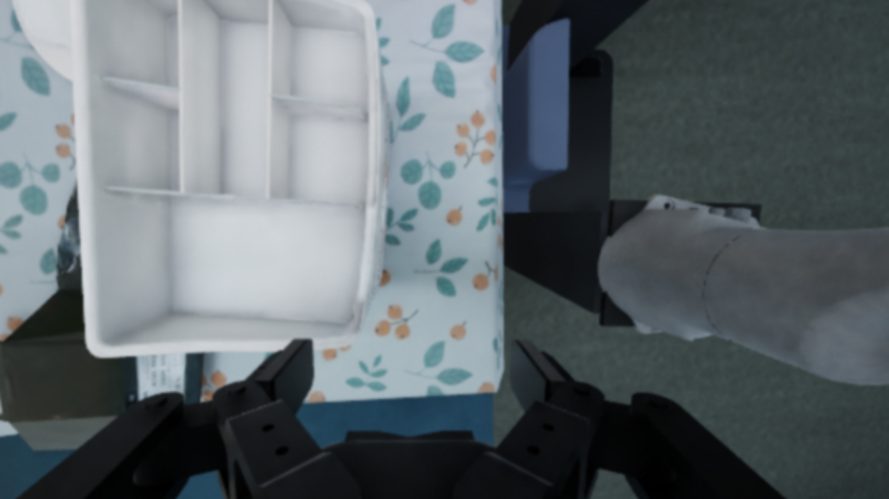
Give the two-axis move, ignoring depth, that centers the gripper on the spot at x=228, y=146. Answer in cm. A rough figure will do.
12 centimetres to the left, 11 centimetres up.

In gripper-forward terms, how far away is the spot at x=114, y=351 from the tips? Answer in cm. A rough figure will do.
About 3 centimetres.

Say whether the spot at x=114, y=351 is left of the gripper. True or false?
True.

For the spot at x=763, y=325, what's the left/right correction for the gripper? Answer in cm. A rough figure will do.
27 centimetres to the right.

